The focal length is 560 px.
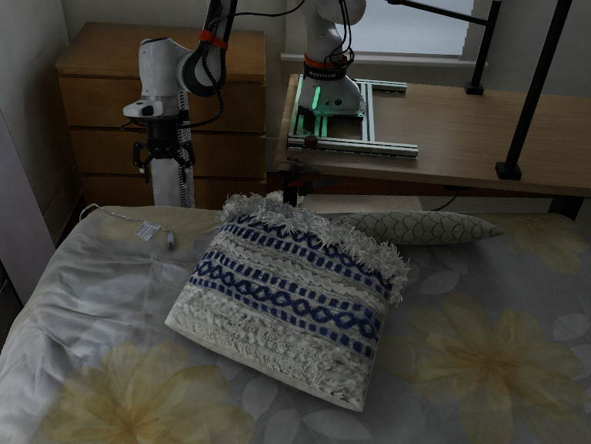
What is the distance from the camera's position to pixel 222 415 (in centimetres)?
103.6

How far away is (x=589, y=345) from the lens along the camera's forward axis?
125.6 cm

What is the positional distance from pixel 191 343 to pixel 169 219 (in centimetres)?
44.4

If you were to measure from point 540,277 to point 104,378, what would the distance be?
1.066m

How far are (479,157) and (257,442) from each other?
1.108m

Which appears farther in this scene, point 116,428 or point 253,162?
point 253,162

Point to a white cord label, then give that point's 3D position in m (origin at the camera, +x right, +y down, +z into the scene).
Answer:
(148, 227), at (-0.385, 0.015, 1.477)

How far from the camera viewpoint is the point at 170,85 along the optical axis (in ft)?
4.349

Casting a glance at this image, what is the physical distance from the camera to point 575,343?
4.131 feet

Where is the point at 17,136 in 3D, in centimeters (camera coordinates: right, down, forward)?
(-101.0, -31.1, 204.3)

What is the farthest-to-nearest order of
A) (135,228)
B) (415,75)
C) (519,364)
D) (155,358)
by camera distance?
(415,75), (135,228), (519,364), (155,358)

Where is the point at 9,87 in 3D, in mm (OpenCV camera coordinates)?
(-1004, -472, 1977)

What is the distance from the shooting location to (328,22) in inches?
67.34

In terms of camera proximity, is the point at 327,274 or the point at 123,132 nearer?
the point at 327,274

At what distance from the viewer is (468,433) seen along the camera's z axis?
1.050 meters

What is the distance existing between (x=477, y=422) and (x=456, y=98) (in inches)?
51.07

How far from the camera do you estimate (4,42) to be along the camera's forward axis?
76.07 inches

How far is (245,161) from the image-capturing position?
93.24 inches

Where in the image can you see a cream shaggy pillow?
[288, 278]
